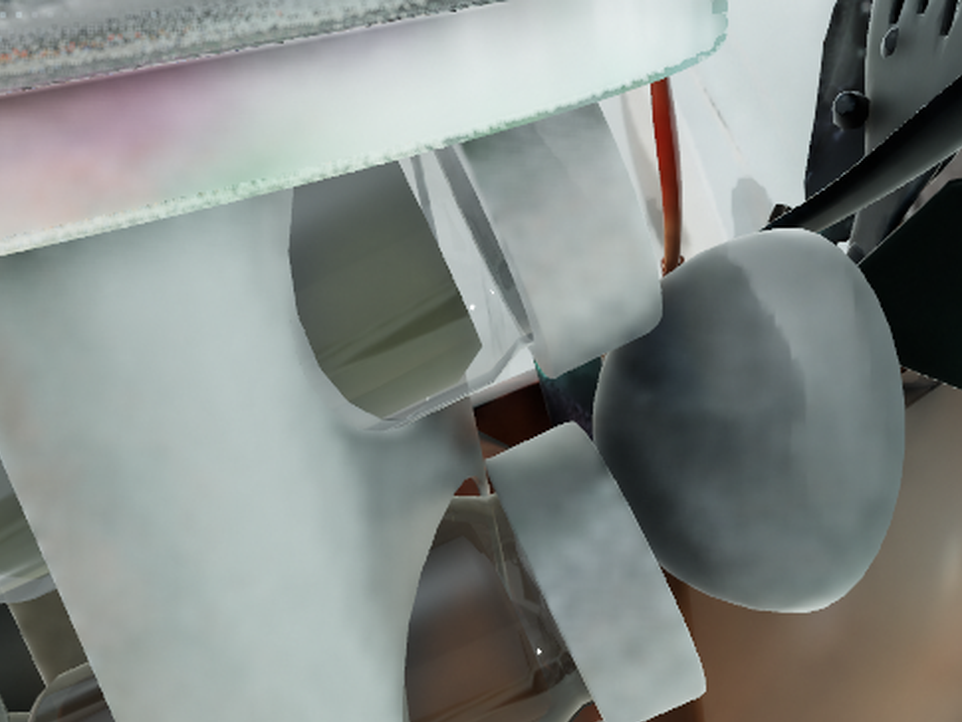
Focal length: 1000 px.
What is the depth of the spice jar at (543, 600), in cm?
13.7
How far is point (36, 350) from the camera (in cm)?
9.6
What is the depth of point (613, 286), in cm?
11.6
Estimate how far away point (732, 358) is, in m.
0.133
